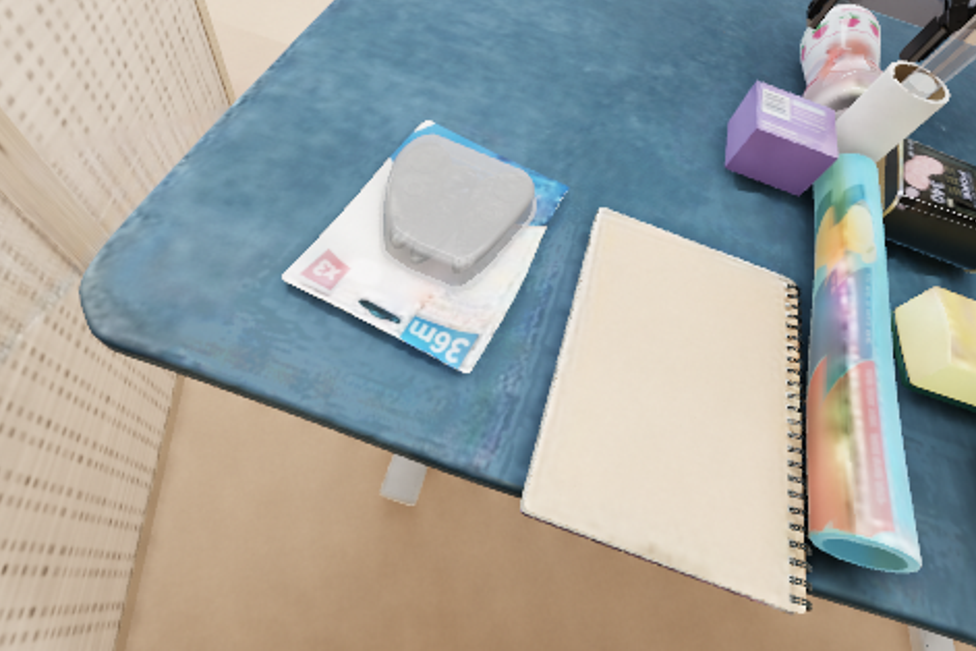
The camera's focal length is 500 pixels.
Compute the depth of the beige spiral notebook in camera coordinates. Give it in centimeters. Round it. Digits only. 27
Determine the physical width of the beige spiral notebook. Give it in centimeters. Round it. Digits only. 15
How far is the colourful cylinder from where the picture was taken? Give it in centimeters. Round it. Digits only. 27
